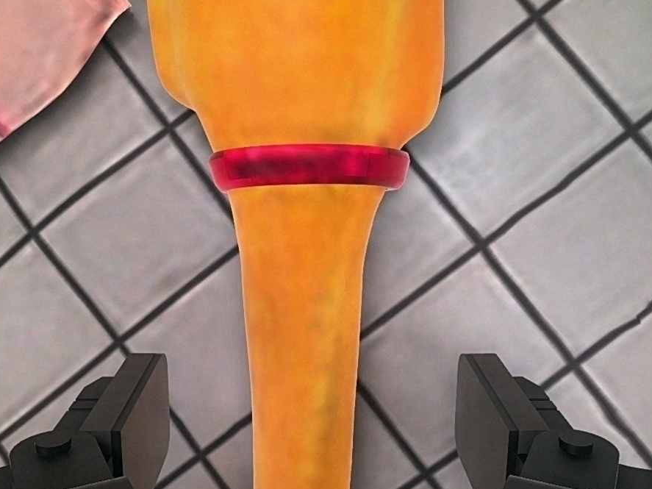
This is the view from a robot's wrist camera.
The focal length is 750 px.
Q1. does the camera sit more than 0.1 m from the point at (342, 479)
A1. Yes

